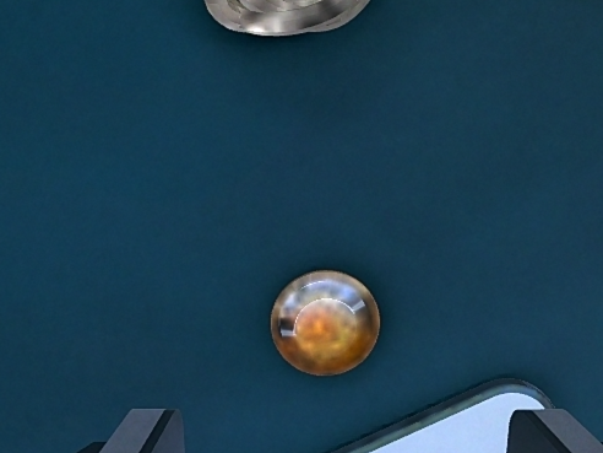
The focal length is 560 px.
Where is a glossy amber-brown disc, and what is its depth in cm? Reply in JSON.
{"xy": [320, 339], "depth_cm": 15.2}
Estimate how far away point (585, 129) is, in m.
0.149
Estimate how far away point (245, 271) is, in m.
0.157
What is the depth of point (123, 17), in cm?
14.2
